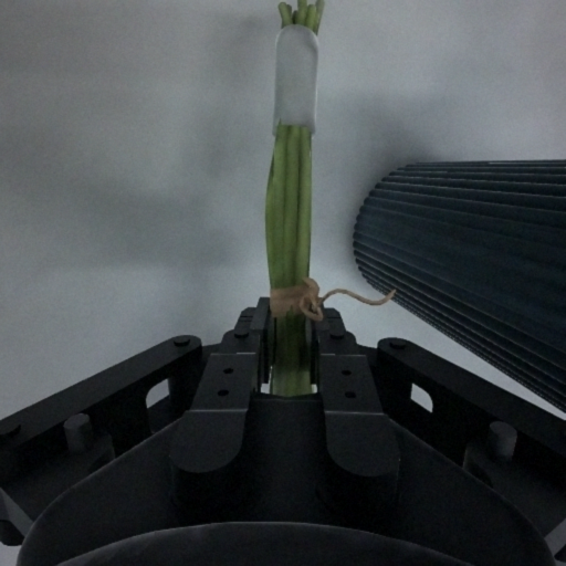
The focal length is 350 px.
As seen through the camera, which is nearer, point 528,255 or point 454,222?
point 528,255

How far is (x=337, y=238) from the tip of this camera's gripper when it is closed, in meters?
0.10

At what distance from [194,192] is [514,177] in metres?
0.16

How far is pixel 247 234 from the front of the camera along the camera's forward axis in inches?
8.82

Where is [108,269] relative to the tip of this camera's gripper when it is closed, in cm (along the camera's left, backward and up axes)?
(10.6, -5.5, 2.6)

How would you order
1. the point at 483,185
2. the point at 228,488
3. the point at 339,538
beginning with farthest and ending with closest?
the point at 483,185
the point at 228,488
the point at 339,538

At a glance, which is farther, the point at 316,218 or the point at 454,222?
the point at 316,218

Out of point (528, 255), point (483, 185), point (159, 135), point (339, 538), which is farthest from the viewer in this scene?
point (159, 135)

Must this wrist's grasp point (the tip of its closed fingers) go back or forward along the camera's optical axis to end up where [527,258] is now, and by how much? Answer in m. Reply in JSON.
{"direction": "back", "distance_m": 0.037}

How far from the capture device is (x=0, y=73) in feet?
0.56

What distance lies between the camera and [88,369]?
8.87 inches

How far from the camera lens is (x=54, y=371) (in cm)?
22.0

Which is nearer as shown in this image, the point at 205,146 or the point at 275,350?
the point at 275,350

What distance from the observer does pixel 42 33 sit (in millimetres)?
170

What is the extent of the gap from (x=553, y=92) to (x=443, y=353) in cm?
20.5

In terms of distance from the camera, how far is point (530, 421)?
7.6 centimetres

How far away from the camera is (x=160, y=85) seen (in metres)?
0.19

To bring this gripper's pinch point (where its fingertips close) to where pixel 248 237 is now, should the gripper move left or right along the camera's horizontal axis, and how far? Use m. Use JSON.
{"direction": "left", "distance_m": 0.025}

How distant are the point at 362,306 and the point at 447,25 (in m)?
0.18

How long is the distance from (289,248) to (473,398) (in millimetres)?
79

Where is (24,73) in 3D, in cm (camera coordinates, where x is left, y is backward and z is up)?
(12.6, -17.3, 10.2)

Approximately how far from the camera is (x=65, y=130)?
18.4cm

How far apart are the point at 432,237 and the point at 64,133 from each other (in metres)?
0.19

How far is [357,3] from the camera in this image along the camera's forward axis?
0.20 m

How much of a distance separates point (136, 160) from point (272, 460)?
0.597ft

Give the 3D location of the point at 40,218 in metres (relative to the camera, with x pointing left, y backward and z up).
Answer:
(0.132, -0.193, 0.035)

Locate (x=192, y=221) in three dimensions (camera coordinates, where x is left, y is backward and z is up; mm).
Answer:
(54, -213, 37)
